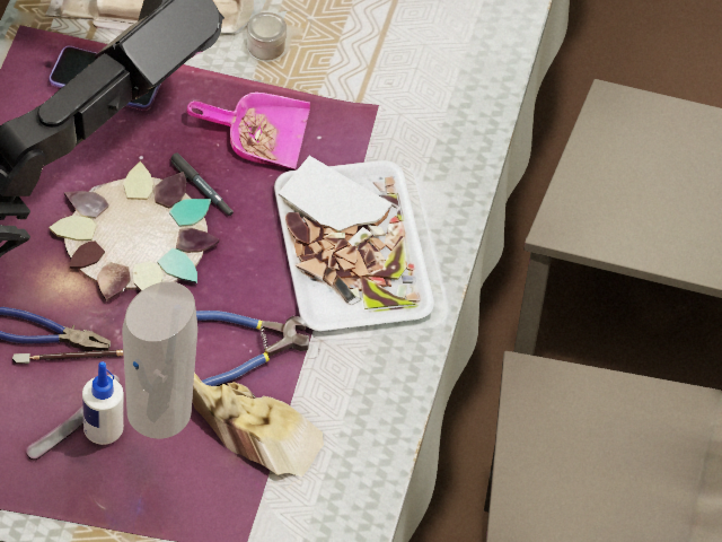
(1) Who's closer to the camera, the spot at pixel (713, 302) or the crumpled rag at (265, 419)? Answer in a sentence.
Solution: Between the crumpled rag at (265, 419) and the spot at pixel (713, 302), the nearer to the camera turns out to be the crumpled rag at (265, 419).
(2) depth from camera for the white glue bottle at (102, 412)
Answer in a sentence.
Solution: From where the picture was taken, the white glue bottle at (102, 412) is about 3.73 m away.
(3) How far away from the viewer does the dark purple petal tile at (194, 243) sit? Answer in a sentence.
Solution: Relative to the camera, the dark purple petal tile at (194, 243) sits at a depth of 4.00 m.
